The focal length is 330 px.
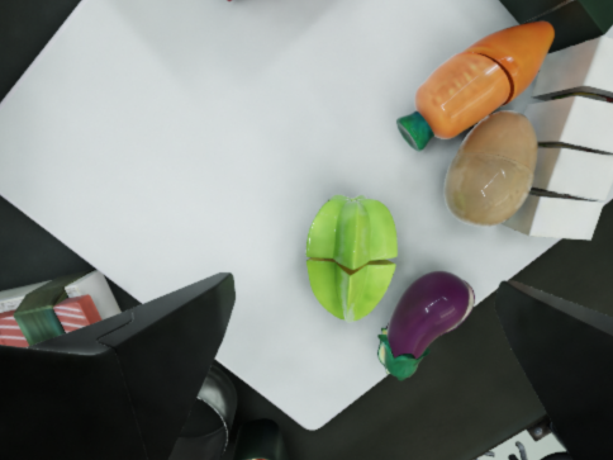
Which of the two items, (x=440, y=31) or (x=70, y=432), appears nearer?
(x=70, y=432)

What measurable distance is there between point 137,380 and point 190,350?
0.018m

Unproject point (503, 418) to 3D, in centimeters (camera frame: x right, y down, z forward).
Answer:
(16.5, 15.8, 25.1)

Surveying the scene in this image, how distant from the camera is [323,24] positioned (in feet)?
0.580

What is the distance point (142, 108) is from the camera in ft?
0.612

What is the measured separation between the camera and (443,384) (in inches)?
9.52

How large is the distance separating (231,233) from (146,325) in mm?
136

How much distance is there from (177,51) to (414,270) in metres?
0.180

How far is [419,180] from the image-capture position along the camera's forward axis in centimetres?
19.6

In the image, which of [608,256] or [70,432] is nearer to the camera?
[70,432]

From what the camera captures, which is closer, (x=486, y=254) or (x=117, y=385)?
(x=117, y=385)

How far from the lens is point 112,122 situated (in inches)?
7.41

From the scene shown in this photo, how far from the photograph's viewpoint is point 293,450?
10.07 inches

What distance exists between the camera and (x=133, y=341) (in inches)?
2.50

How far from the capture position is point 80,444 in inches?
2.07

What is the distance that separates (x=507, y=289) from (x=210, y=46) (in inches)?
6.93

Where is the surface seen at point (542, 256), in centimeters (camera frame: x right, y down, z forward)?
(16.5, 1.9, 21.6)
